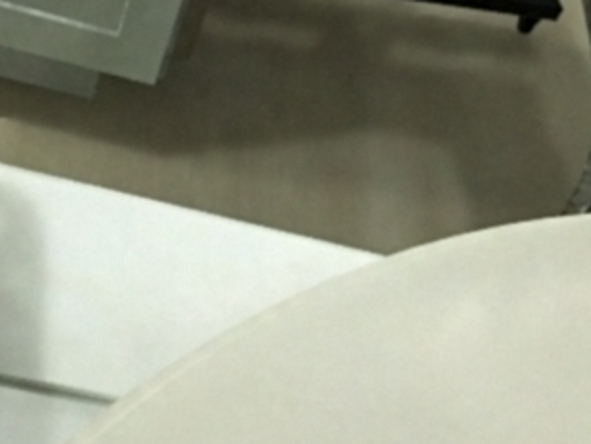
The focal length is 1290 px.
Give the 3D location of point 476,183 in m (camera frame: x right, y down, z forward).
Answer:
(0.260, -0.055, 1.868)

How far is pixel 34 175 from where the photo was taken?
31.9 cm

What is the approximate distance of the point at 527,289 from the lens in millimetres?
105

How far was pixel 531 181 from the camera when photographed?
191.2 centimetres

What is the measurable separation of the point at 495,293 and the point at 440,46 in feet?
6.538

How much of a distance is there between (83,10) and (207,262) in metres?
1.237

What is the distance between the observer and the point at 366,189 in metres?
1.783

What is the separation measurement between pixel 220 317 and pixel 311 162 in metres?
1.480

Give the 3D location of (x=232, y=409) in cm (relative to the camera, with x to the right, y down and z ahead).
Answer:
(-0.4, 1.3, 8.8)

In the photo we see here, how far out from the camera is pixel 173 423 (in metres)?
0.086

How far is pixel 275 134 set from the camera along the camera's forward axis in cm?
179.8

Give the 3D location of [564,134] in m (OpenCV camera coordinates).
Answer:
(0.418, -0.136, 2.016)

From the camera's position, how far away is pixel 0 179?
314mm

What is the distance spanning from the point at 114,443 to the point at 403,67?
1936 mm

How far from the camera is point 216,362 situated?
90mm

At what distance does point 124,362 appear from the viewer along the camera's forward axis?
0.952 feet

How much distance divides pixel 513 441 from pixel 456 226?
1711 millimetres

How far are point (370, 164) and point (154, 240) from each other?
1.513 meters
